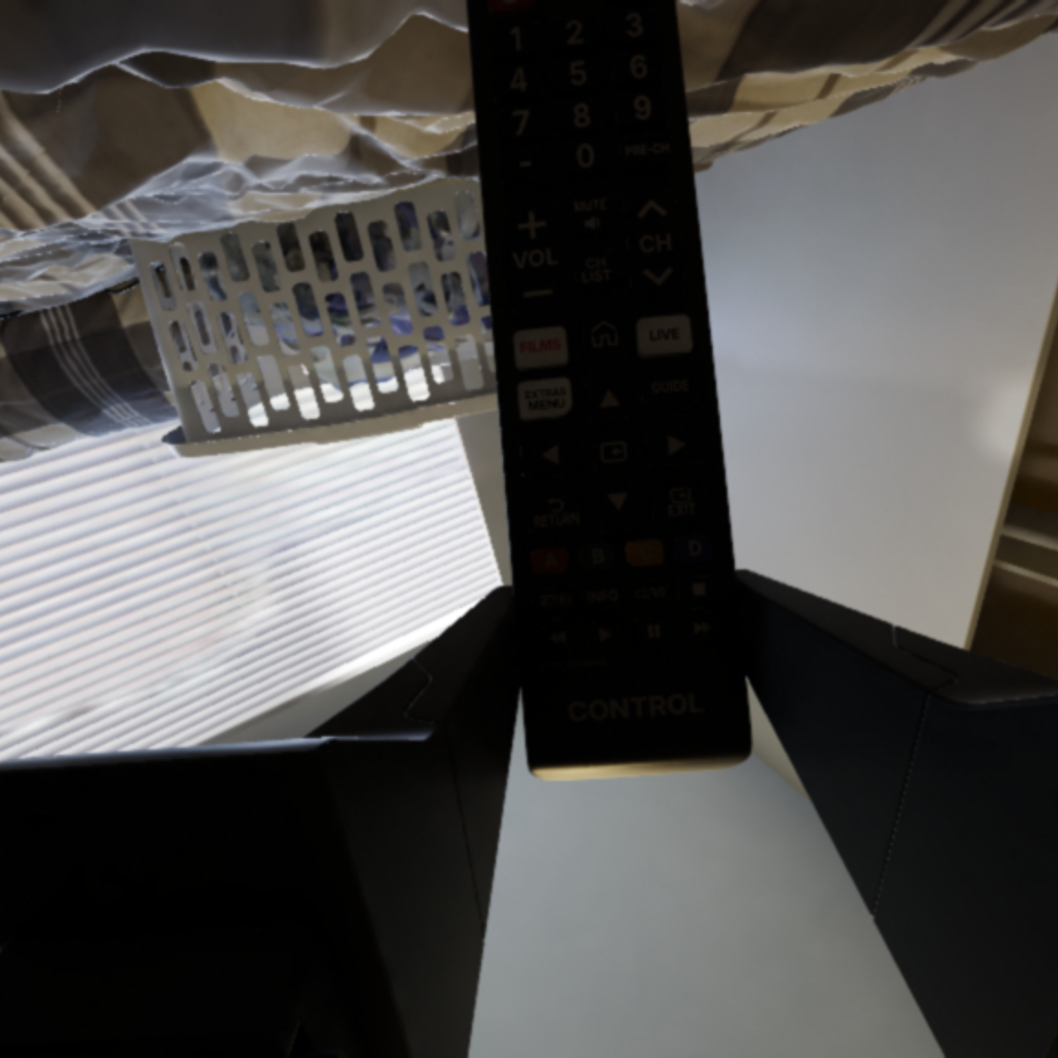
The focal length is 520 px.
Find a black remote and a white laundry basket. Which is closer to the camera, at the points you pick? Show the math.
Black remote: at (641, 461), depth ≈ 9.9 cm
White laundry basket: at (406, 416), depth ≈ 60.1 cm
Comparison: 9.9 < 60.1
Closer to the camera: black remote
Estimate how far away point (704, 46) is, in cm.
17.8
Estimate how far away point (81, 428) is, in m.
0.94
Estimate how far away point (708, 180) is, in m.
1.17
